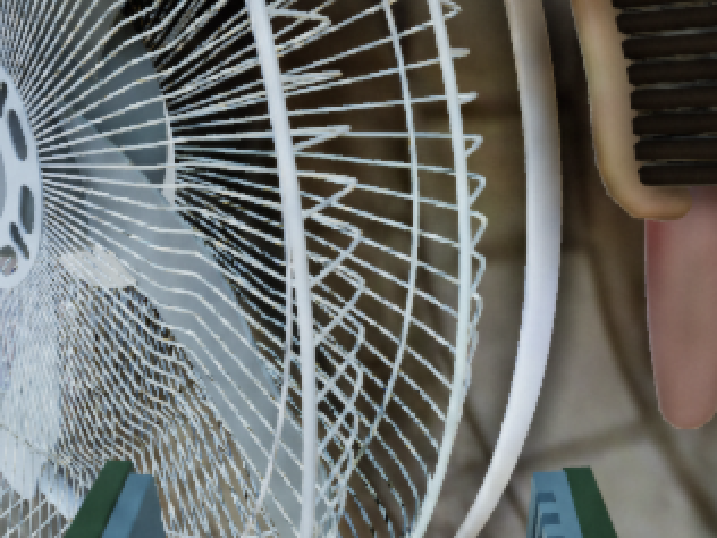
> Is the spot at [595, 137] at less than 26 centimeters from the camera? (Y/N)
Y
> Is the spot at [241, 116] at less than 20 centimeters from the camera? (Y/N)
N
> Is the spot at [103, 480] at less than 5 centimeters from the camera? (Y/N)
N
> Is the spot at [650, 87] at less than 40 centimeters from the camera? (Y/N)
Y
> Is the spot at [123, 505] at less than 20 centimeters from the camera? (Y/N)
Y
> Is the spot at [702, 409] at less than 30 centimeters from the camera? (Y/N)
Y
